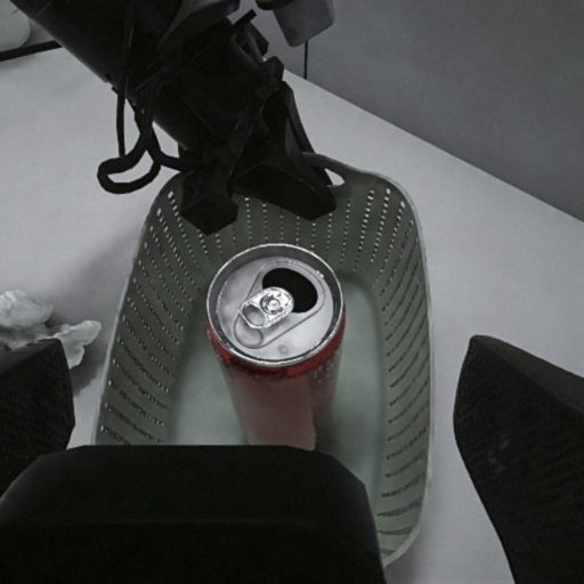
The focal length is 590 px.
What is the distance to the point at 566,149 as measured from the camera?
0.414 metres

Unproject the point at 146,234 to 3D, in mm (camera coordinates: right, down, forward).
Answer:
(-79, -31, 319)

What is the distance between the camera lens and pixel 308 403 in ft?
0.856

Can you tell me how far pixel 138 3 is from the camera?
24.5 cm

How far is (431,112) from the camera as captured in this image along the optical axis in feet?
1.531

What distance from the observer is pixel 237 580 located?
0.027 m

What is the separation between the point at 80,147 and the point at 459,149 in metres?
0.312

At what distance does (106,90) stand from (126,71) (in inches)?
12.61

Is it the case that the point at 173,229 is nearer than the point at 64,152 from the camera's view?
Yes

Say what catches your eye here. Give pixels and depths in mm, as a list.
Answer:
- red cola can (292, 357): 223 mm

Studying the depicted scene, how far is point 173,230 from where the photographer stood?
353 mm

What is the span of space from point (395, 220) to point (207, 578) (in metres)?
0.327

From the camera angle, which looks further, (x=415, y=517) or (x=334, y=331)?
(x=415, y=517)

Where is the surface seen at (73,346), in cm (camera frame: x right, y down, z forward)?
(-13.7, 3.4, 36.8)

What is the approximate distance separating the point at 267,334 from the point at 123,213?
269 mm

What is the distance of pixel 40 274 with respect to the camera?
1.405 ft

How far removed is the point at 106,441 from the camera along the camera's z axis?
27.4 centimetres

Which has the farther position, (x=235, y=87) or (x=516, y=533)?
(x=235, y=87)
